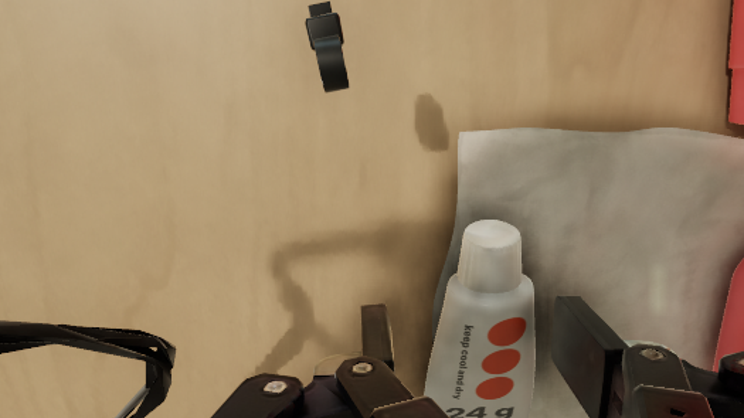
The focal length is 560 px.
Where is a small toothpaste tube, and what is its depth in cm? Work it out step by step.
Pixel: (498, 373)
Edges: (431, 352), (535, 352)
Apparent span = 535 - 431 = 104 px
Real span ≈ 3.3 cm
Depth = focal length × real span / apparent span = 560 × 3.3 / 104 = 17.8 cm
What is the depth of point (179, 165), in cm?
16.4
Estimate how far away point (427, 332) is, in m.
0.185
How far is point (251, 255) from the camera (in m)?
0.174
